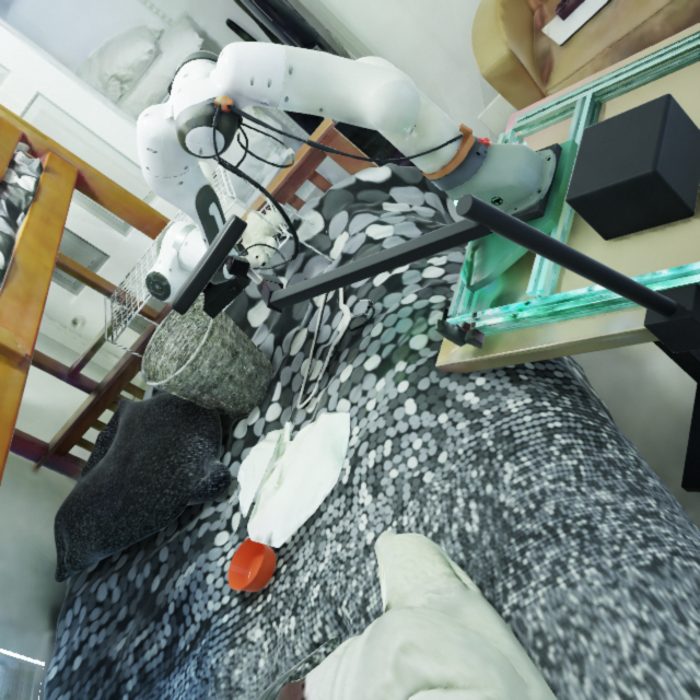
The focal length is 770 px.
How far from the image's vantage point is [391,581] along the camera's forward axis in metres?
1.222

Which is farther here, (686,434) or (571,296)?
(686,434)

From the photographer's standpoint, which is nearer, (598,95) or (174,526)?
(598,95)

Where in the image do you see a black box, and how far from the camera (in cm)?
(638, 150), 124.9 cm

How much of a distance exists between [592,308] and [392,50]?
205.7 centimetres

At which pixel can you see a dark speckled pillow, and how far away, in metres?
(139, 497), 2.036 metres

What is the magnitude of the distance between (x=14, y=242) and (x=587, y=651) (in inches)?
56.01

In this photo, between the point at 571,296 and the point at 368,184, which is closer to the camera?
the point at 571,296

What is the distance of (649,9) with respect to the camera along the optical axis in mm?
2330

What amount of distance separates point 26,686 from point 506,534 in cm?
160.6

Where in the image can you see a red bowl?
[253, 561]

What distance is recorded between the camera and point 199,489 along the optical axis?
1.950 metres

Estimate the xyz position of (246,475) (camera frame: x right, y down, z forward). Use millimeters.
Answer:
(-229, 278, 1711)

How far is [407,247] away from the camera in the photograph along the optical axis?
100.3cm

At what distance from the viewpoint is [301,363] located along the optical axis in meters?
1.990

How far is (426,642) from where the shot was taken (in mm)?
1004

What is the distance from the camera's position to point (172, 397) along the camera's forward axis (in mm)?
2243

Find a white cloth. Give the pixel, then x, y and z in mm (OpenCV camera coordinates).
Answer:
(281, 485), at (-148, 292, 1668)

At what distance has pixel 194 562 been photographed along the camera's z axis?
6.057 feet

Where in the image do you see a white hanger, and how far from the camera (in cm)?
(345,310), 194.1 cm

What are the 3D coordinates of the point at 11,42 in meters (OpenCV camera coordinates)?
(-1.214, -1.104, 2.764)

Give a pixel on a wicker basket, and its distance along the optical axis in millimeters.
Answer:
(237, 407), 2068 millimeters

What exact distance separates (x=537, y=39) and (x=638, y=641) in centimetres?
231.5
